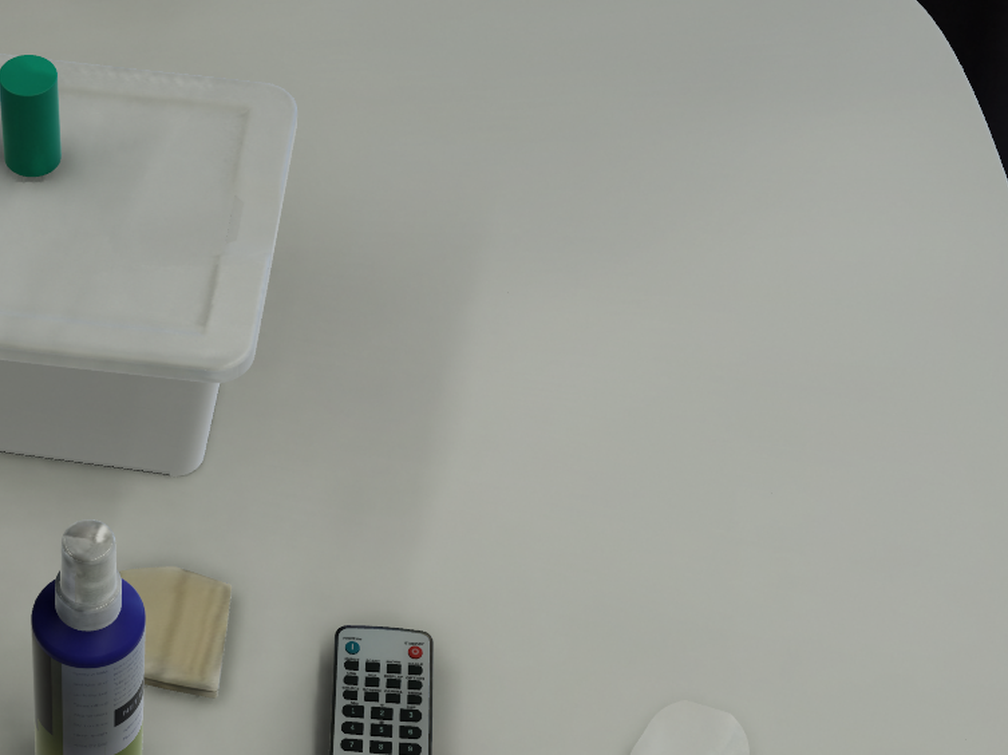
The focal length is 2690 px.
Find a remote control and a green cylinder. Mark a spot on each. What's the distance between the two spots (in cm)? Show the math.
Remote control: at (396, 661), depth ≈ 132.7 cm
Green cylinder: at (28, 91), depth ≈ 133.6 cm
Difference across the image ≈ 33.6 cm
Depth difference = 133.6 − 132.7 = 0.9 cm
Straight-line distance = √(difference across the image² + depth difference²) = √(33.6² + 0.9²) = 33.6 cm
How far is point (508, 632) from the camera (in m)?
1.36
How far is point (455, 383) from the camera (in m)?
1.47
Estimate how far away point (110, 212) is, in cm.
137.1
